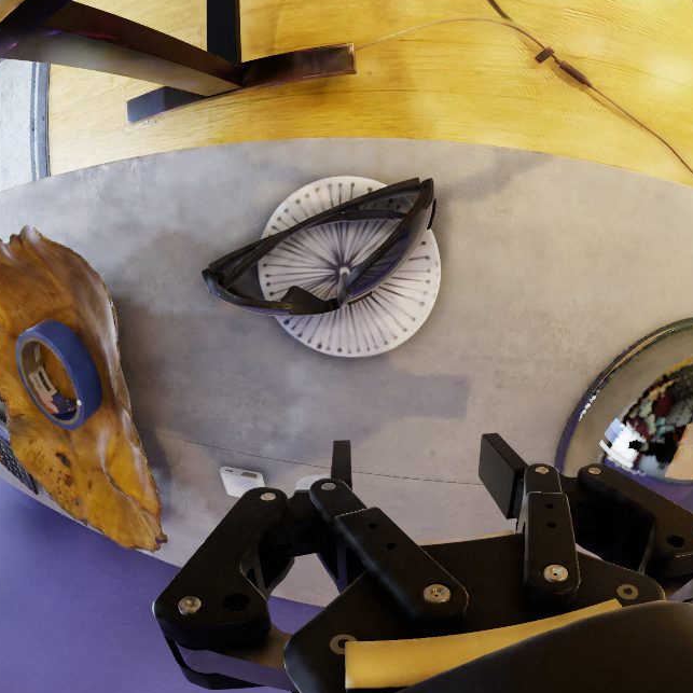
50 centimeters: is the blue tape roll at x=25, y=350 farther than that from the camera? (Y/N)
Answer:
N
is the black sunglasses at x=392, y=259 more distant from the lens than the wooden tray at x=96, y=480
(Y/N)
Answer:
N
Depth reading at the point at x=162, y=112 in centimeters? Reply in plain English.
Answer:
Depth: 80.3 centimeters.
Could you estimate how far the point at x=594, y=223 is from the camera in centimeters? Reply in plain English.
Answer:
I'd estimate 17.8 centimeters.
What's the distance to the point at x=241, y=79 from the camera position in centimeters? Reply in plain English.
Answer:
Close to 73.4 centimeters.
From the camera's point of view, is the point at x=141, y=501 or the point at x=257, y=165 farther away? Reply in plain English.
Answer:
It's the point at x=141, y=501.
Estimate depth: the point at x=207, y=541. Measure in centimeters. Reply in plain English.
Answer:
About 8.6 centimeters from the camera.
